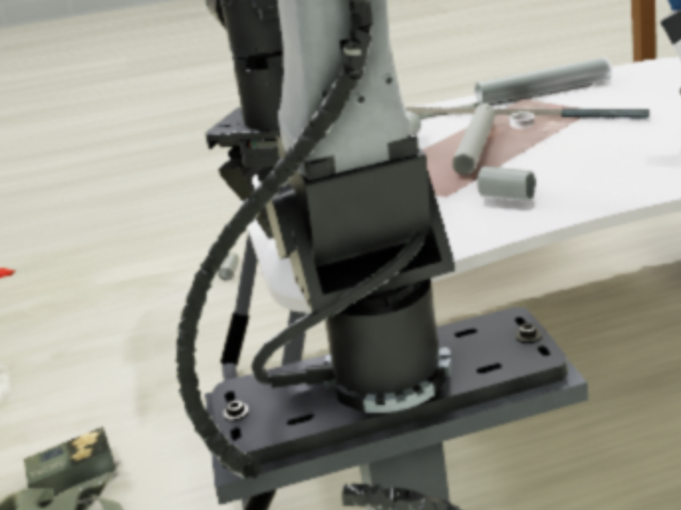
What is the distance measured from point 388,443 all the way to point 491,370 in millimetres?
75

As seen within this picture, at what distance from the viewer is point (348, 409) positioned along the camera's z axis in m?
0.506

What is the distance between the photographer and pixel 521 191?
0.717m

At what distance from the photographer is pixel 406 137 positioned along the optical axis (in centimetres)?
45.7

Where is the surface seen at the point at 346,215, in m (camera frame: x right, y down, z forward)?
(0.004, -0.022, 0.466)

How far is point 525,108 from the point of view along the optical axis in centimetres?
93.5

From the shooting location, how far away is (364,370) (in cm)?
49.3

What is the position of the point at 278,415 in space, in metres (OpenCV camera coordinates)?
(-0.032, 0.086, 0.511)

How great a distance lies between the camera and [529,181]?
0.736 metres

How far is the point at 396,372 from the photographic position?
49.2cm

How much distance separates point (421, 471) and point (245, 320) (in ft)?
1.583

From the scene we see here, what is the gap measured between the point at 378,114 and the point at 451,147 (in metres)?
0.429

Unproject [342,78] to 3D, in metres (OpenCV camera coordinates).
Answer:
(0.001, -0.084, 0.416)

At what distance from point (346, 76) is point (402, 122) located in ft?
0.162

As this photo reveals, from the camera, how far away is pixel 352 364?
49.5cm

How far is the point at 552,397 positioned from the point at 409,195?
0.143 meters

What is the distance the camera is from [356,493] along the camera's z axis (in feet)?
1.430
